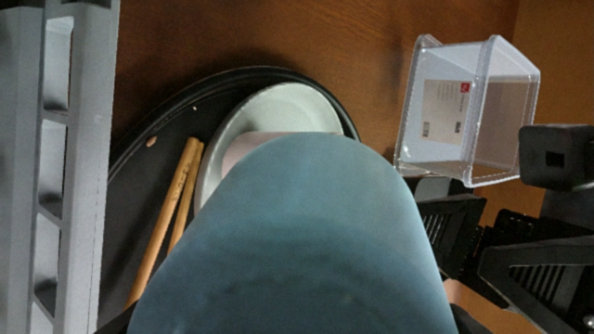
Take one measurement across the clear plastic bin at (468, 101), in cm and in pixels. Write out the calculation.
Actual size ≈ 16.7 cm
Edges: (459, 179), (484, 40)
Size in pixels = √((484 - 459)² + (179 - 40)²) = 141 px
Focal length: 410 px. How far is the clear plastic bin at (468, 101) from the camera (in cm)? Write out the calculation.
Distance from the camera = focal length × actual size / size in pixels = 410 × 16.7 / 141 = 48.6 cm
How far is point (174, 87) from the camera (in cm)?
28.5
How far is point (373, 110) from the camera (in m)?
0.50
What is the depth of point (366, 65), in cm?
47.1
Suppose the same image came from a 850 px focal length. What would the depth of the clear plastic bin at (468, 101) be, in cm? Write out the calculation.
Distance from the camera = focal length × actual size / size in pixels = 850 × 16.7 / 141 = 100.7 cm
